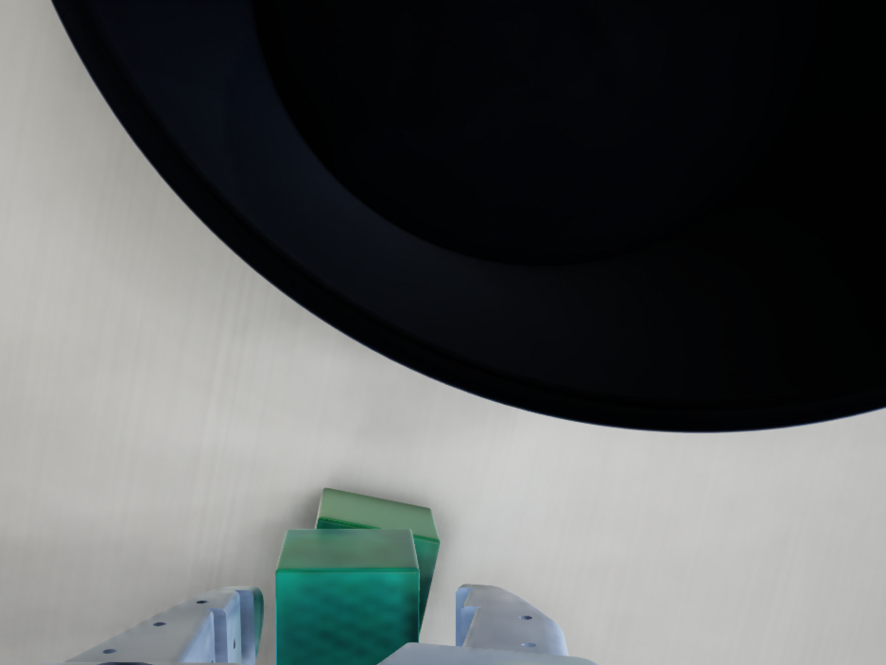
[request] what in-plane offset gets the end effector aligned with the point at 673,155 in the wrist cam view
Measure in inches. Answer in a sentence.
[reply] Adjust 2.0 inches to the right and 2.8 inches up.
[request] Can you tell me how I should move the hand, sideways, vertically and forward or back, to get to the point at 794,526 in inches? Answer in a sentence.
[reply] The point at 794,526 is 3.1 inches to the right, 0.1 inches up and 1.2 inches forward.
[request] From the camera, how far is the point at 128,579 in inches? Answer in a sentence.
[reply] I'd estimate 6.9 inches.
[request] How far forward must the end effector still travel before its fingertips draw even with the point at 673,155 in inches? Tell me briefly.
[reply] 0.9 inches.
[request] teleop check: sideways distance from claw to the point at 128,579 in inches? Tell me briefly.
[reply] For the point at 128,579: 1.7 inches to the left.
